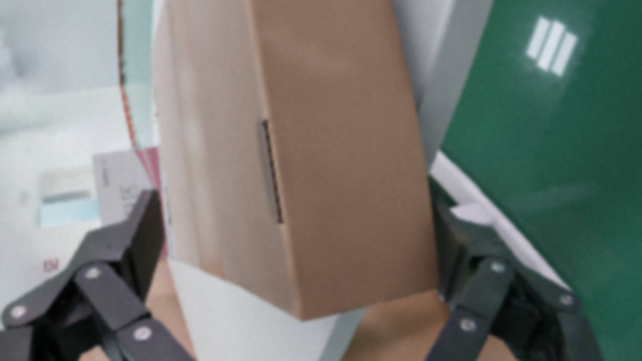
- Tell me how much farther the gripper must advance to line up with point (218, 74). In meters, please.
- 0.014 m.
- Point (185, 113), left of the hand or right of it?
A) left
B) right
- A
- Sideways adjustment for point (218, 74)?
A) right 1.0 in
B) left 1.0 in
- B
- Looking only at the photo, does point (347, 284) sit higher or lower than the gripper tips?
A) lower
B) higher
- A
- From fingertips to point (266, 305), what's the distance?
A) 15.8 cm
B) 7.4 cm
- A
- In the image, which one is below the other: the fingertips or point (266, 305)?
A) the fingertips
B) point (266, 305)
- B
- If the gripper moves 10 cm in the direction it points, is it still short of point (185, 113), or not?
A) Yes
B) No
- B
